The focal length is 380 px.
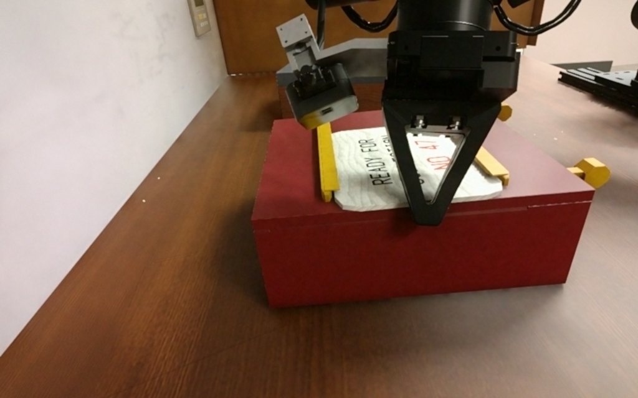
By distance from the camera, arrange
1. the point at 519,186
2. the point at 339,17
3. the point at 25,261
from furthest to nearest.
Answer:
the point at 339,17 → the point at 25,261 → the point at 519,186

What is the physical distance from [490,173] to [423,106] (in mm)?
81

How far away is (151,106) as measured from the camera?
0.579 metres

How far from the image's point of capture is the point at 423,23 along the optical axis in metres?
0.220

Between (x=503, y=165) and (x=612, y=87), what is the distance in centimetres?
53.5

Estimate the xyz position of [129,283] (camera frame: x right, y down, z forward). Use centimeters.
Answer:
(-17.1, 7.6, 34.1)

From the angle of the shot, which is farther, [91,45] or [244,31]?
[244,31]

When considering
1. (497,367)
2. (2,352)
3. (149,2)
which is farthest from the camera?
(149,2)

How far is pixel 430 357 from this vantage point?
0.250 m

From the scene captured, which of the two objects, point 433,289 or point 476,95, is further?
point 433,289

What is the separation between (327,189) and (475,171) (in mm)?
110

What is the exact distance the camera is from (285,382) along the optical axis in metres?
0.243

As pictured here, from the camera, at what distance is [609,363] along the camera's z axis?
235 mm

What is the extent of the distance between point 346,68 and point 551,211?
17.0 centimetres

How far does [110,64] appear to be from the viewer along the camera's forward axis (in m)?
0.472

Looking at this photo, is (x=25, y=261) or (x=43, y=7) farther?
(x=43, y=7)

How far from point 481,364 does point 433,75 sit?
181mm

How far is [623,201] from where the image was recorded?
1.260ft

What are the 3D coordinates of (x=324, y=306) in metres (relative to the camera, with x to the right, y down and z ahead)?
(0.004, 0.084, 0.296)

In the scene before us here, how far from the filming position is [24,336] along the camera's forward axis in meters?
0.297

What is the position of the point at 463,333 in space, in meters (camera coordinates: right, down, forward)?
(0.101, 0.093, 0.264)

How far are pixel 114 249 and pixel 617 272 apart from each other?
455 millimetres

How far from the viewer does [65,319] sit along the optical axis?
309 mm
